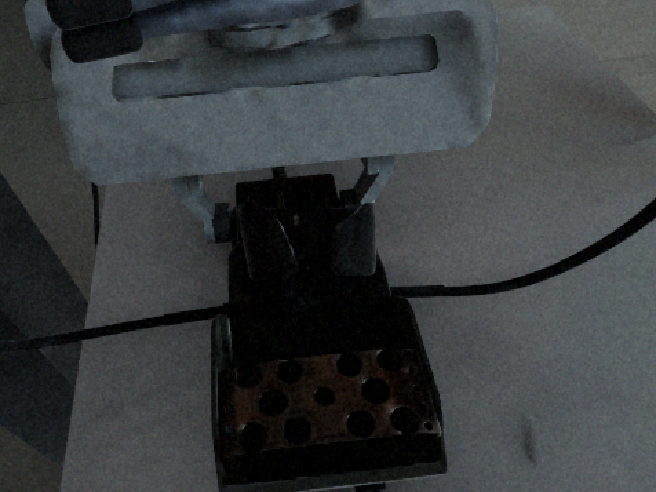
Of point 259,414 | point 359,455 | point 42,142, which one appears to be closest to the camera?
point 259,414

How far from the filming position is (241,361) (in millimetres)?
173

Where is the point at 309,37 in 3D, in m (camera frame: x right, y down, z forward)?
(-0.008, -0.083, 0.199)

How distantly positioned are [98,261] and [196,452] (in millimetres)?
138

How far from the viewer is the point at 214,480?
0.208m

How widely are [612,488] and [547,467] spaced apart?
25mm

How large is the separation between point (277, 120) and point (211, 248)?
0.103 metres

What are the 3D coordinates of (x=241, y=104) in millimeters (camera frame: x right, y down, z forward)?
(-39, -63, 219)

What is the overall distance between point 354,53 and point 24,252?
49.2 centimetres

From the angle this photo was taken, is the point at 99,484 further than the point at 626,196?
No

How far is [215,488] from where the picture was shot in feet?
0.674

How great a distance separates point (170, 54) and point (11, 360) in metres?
0.508

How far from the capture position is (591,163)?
0.347 meters

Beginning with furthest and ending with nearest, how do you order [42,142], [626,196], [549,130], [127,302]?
[42,142] → [549,130] → [626,196] → [127,302]

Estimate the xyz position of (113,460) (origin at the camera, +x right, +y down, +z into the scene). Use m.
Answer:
(-0.098, 0.099, 0.212)

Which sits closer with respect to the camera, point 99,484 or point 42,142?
point 99,484

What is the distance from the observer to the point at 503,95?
15.70 inches

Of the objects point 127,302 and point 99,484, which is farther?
point 127,302

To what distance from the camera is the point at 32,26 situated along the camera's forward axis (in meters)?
0.201

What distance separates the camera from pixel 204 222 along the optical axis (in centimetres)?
25.9

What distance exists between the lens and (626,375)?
24.6 cm

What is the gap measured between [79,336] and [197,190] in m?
0.093

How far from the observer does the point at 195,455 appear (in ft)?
0.703
